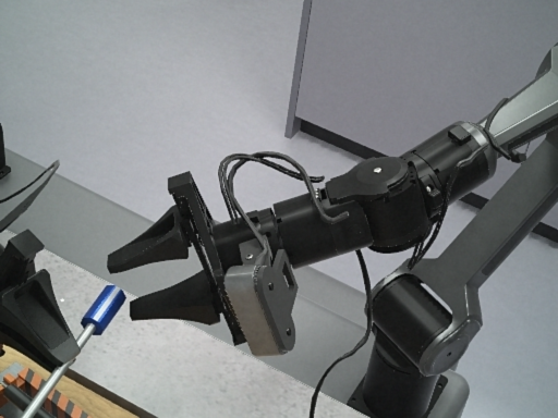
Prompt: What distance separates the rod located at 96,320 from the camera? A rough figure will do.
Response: 3 feet

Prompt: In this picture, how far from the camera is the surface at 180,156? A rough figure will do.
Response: 8 feet

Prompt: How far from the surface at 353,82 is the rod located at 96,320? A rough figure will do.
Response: 5 feet

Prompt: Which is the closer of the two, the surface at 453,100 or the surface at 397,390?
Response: The surface at 397,390

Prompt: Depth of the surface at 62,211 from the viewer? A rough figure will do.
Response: 4 feet

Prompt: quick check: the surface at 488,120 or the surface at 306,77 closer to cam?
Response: The surface at 488,120

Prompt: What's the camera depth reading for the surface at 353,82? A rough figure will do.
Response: 8 feet

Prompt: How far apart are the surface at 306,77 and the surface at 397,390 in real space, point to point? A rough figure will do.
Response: 5 feet

